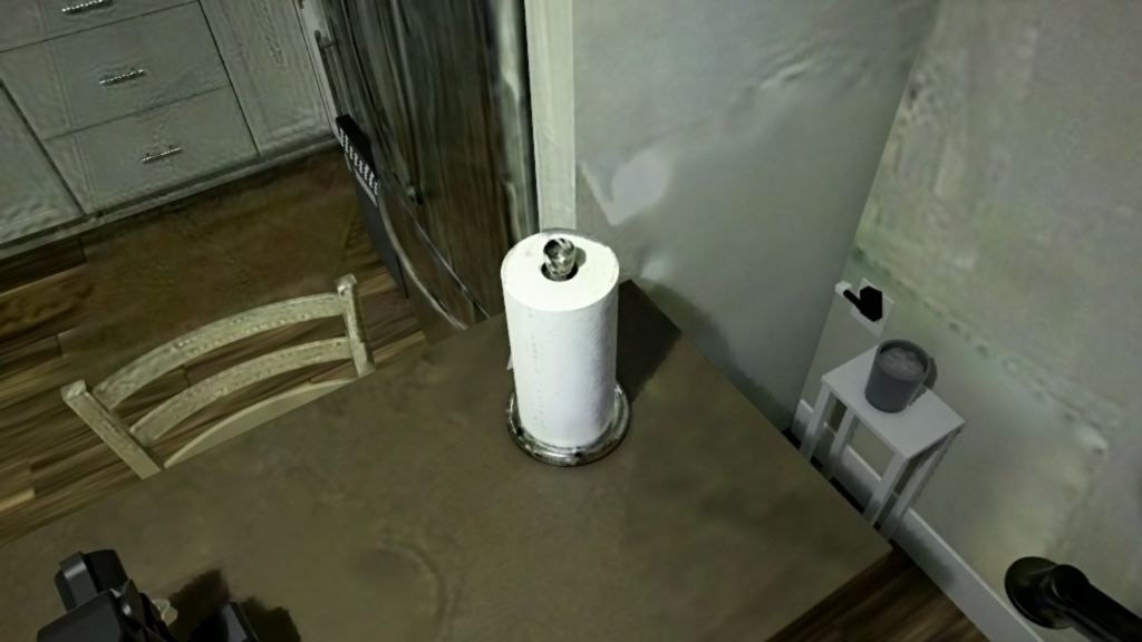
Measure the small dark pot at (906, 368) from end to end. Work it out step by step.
True size ~ 15.3 cm
Edges: (873, 406), (914, 343)
Apparent size = sqrt((914 - 873)**2 + (406 - 343)**2) = 75 px
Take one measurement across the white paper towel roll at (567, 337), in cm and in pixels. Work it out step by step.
True size ~ 13.4 cm
Edges: (509, 337), (616, 337)
Apparent size = 616 - 509 = 107 px
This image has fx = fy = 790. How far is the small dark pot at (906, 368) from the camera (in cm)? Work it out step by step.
Depth = focal length * true size / apparent size = 790 * 15.3 / 75 = 161.2 cm
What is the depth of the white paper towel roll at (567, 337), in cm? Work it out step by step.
Depth = focal length * true size / apparent size = 790 * 13.4 / 107 = 98.9 cm
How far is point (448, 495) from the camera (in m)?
1.077
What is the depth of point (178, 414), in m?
1.307
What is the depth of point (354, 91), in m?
2.432
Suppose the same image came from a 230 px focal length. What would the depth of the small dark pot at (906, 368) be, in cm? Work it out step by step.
Depth = focal length * true size / apparent size = 230 * 15.3 / 75 = 46.9 cm
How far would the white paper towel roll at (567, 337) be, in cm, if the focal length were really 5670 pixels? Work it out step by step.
Depth = focal length * true size / apparent size = 5670 * 13.4 / 107 = 710.1 cm
